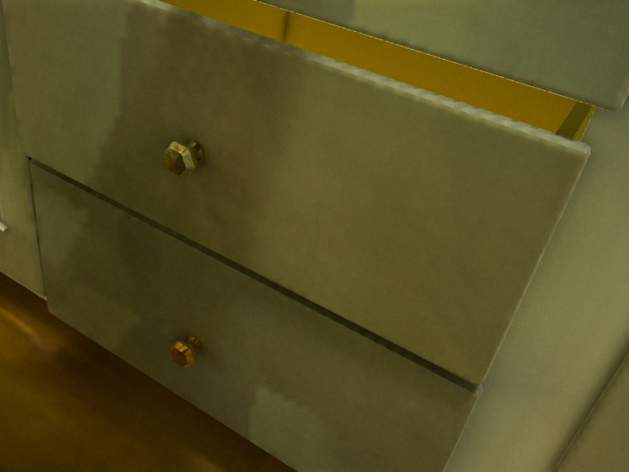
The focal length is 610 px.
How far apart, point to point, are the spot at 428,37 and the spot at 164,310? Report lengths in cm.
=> 40
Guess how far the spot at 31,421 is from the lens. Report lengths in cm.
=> 76
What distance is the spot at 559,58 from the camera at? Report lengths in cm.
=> 35
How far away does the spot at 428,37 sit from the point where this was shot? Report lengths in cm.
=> 38
